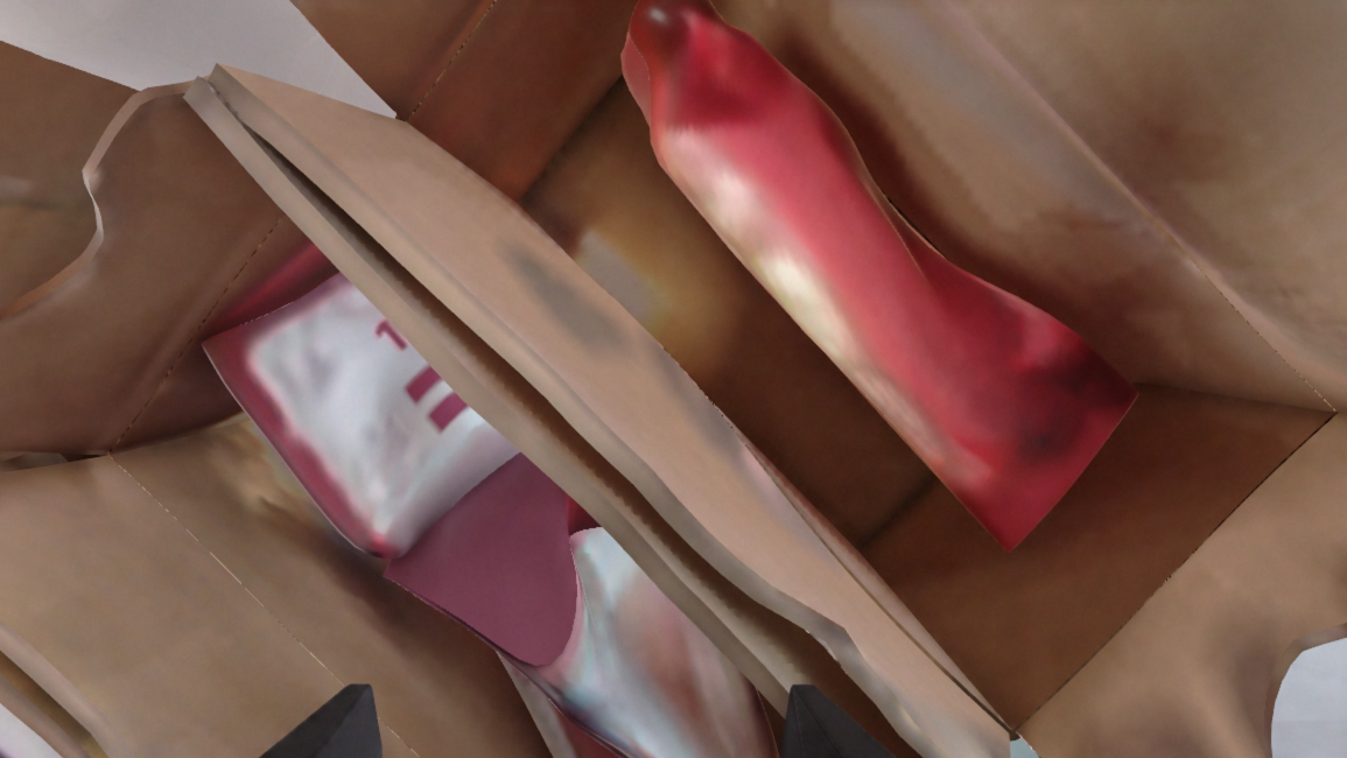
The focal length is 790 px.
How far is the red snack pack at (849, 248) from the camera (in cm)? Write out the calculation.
Physical span ≈ 16.1 cm
Opposite edges: (628, 27), (1078, 477)
Span in pixels = √((1078 - 628)² + (477 - 27)²) = 636 px
Depth = focal length × physical span / span in pixels = 790 × 16.1 / 636 = 20.0 cm
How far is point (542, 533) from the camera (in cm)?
21.5
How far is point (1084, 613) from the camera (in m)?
0.201
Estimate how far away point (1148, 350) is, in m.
0.229
